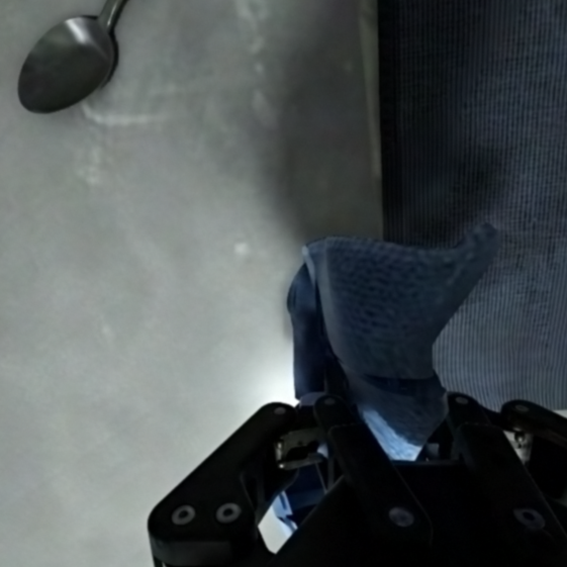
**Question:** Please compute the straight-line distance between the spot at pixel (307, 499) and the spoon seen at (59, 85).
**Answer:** roughly 10.9 inches

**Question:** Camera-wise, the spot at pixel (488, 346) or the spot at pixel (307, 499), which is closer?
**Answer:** The spot at pixel (307, 499) is in front.

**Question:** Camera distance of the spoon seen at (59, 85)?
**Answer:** I'd say 8.8 inches.

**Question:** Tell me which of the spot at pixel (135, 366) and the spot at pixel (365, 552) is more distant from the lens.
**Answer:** The spot at pixel (135, 366), by depth.

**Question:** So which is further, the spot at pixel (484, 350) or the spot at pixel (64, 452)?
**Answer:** Farther: the spot at pixel (64, 452)

